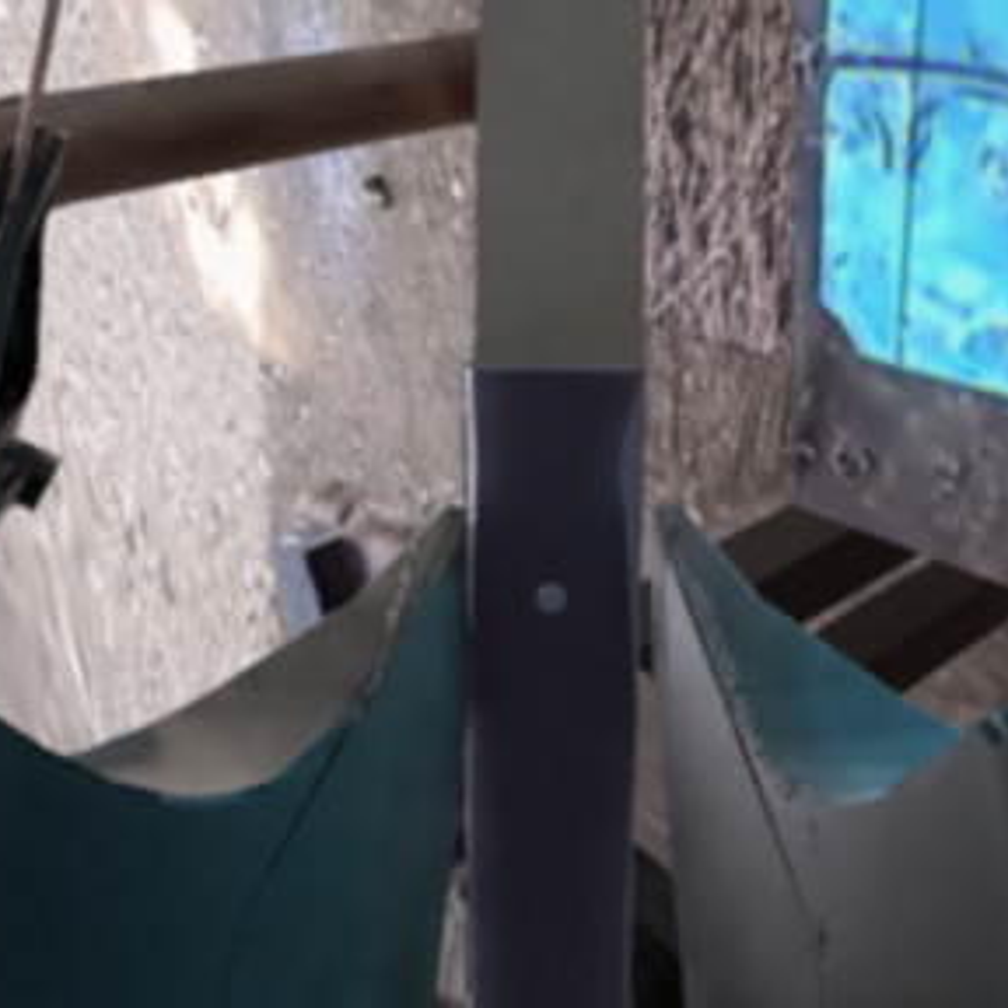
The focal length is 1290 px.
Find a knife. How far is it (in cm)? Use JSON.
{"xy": [540, 712], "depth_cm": 14.5}
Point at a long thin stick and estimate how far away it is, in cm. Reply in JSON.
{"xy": [22, 138], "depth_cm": 33.7}
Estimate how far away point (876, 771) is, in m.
0.071
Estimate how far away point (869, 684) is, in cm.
9.2
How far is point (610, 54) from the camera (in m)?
0.135
